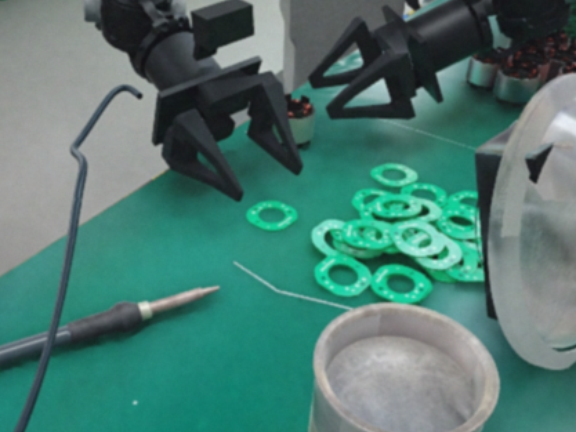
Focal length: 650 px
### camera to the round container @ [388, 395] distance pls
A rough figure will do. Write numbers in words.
thirty-three centimetres

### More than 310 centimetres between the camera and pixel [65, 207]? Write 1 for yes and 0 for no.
0

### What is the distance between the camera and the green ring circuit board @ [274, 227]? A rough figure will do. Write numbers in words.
fifty-four centimetres

